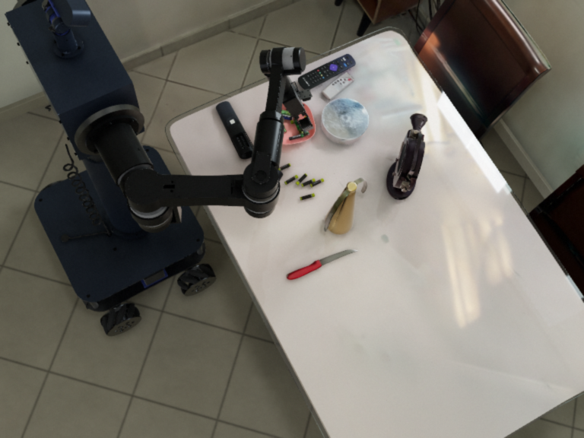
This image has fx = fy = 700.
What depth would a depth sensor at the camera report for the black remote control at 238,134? 7 feet.
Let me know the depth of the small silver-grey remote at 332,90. 7 feet.
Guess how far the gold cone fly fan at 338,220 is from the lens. 6 feet.
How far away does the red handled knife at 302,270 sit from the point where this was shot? 6 feet.
